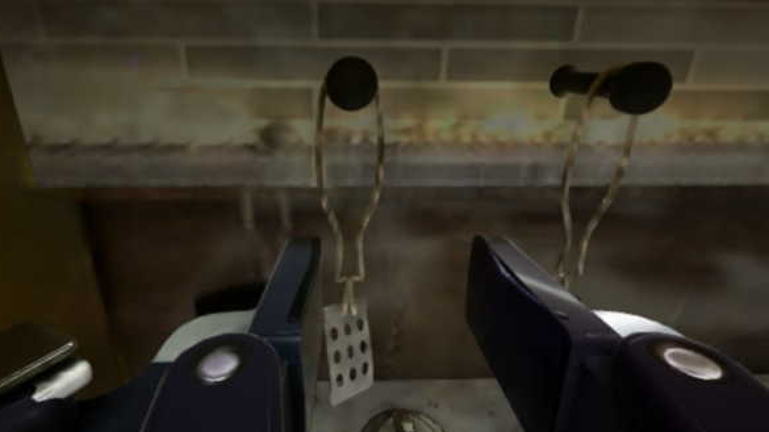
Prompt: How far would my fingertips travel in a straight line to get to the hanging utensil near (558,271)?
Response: ~10.9 centimeters.

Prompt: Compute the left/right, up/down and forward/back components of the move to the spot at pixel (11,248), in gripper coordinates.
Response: Left: 15.6 centimeters, then down: 2.5 centimeters, then forward: 7.0 centimeters.

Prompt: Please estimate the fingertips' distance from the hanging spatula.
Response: ~8.3 centimeters.

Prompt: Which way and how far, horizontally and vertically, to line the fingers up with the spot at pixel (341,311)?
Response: Left: 1.4 centimeters, then down: 5.2 centimeters.

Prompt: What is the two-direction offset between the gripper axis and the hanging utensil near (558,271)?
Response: Right: 7.9 centimeters, then down: 3.4 centimeters.

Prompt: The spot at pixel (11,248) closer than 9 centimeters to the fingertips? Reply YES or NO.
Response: NO.

